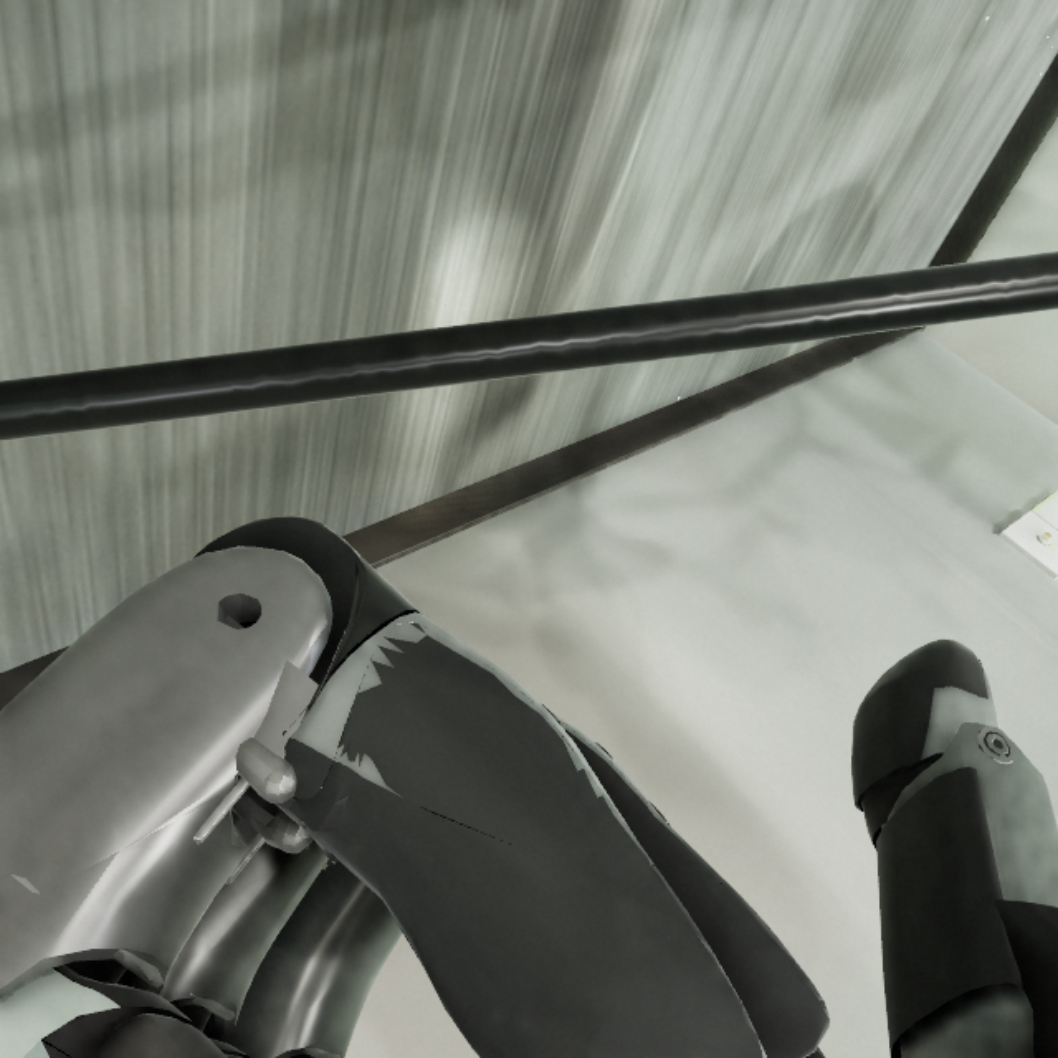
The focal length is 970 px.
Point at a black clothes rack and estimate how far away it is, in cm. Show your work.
Position in the image: (386, 371)
Opposite edges: (525, 317), (532, 374)
Span in pixels = √((532 - 525)² + (374 - 317)²) = 57 px
Real span ≈ 2.1 cm
Depth = focal length × real span / span in pixels = 970 × 2.1 / 57 = 35.7 cm
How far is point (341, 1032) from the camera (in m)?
0.078
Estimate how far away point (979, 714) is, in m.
0.113
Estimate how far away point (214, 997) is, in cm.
6.2
